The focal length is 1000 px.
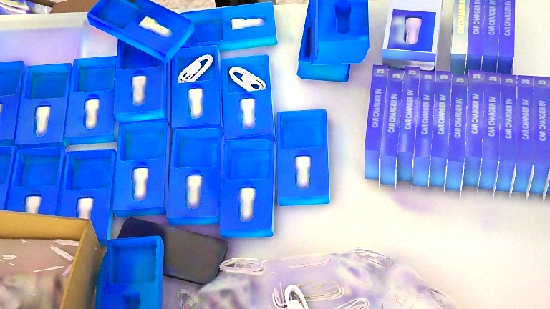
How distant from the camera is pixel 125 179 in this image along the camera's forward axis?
1558 millimetres

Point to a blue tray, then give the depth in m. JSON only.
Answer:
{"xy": [120, 27], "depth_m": 1.650}

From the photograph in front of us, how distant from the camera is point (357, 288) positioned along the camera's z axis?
4.675 ft

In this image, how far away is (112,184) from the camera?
1559 mm

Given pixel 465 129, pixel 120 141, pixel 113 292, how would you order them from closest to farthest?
pixel 113 292, pixel 465 129, pixel 120 141

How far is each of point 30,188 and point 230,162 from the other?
0.32m

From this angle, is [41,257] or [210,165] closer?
[41,257]

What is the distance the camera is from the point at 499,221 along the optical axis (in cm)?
148.7

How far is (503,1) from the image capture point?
1606 mm

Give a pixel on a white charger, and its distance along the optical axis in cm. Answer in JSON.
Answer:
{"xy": [141, 89], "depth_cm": 162.5}

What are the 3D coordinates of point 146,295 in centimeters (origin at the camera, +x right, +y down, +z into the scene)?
(-18.0, 19.8, 140.1)

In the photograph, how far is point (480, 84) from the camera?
1.52 metres

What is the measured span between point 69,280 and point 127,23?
1.563ft

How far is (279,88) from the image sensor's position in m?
1.66

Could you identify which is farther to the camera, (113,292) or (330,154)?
(330,154)

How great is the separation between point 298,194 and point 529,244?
1.138 ft

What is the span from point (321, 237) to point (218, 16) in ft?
1.54

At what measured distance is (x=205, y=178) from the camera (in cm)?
154.6

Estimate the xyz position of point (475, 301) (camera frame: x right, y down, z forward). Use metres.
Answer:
(0.285, 0.209, 1.421)
